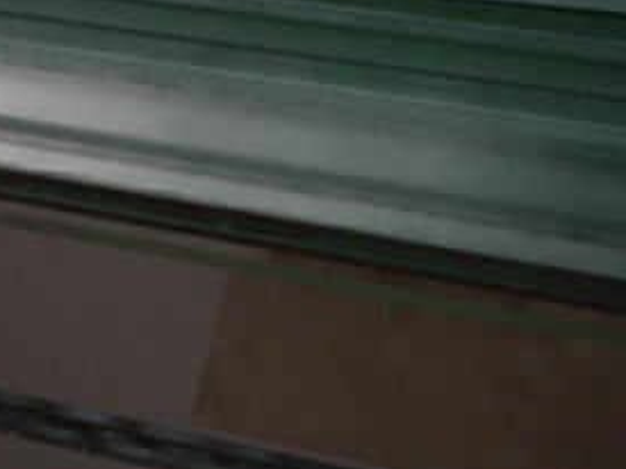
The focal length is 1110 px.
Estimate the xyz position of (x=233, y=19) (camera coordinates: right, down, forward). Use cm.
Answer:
(-2.8, -7.4, 38.0)

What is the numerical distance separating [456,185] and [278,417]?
1.807ft

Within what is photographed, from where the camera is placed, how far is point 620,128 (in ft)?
1.150

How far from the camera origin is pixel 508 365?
0.869 meters

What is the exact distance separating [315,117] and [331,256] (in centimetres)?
4.6

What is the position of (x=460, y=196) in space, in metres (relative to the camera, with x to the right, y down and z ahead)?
(0.046, -0.012, 0.353)

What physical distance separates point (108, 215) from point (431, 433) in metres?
0.522

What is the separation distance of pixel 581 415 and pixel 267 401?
235mm

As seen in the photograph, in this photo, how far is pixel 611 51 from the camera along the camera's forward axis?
1.210 feet

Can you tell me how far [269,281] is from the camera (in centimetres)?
91.8

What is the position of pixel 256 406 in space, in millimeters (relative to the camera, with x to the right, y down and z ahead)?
(-45, 133, 877)

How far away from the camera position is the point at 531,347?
0.873 meters

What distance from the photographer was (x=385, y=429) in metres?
0.859

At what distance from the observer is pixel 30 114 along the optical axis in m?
0.374

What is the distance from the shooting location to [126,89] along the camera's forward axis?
374 mm

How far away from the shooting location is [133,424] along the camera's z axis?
888mm
